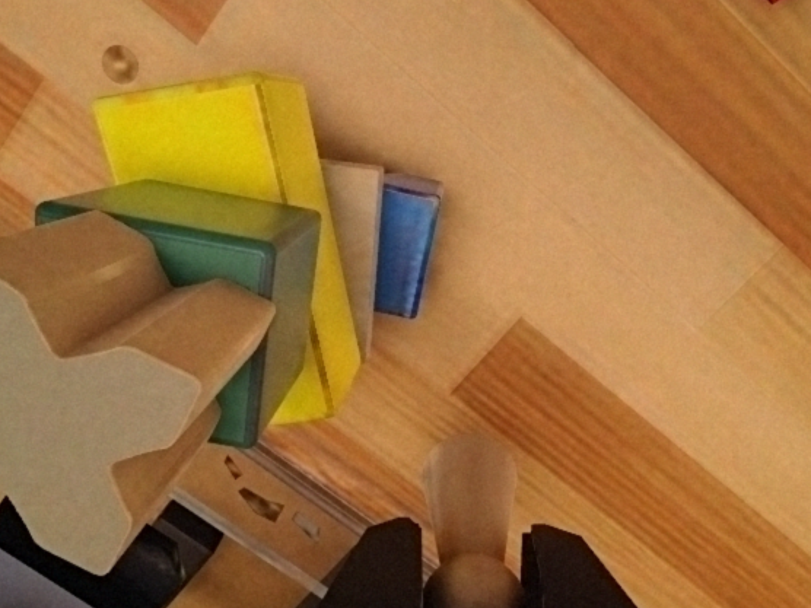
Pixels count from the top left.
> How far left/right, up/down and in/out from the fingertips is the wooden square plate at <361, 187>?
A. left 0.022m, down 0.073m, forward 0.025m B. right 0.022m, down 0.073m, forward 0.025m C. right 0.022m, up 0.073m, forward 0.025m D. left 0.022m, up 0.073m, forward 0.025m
D.
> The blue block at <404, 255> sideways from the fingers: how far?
left 0.014m
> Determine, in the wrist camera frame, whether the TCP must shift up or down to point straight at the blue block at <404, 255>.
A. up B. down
A.
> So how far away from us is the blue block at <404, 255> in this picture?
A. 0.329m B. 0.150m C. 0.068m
B.
